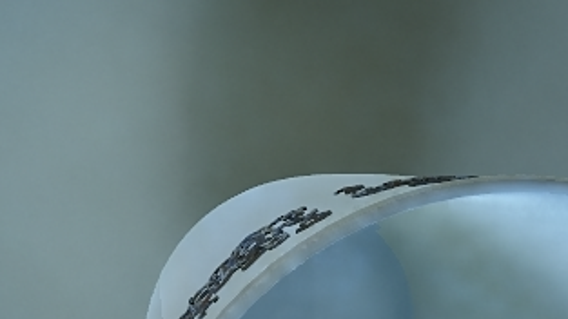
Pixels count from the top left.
The spot at pixel (309, 202) or the spot at pixel (558, 180): which one is farther away from the camera?
Answer: The spot at pixel (309, 202).
How far is the spot at pixel (460, 294) from me, looking through this camera? In inches, please.
Answer: About 7 in from the camera.
Looking at this photo, is the spot at pixel (476, 270) or the spot at pixel (278, 249) farther from where the picture was taken?
Answer: That's the spot at pixel (476, 270).
Quick one: depth of the spot at pixel (507, 318)? In inches, please.
Answer: 7 in or so.
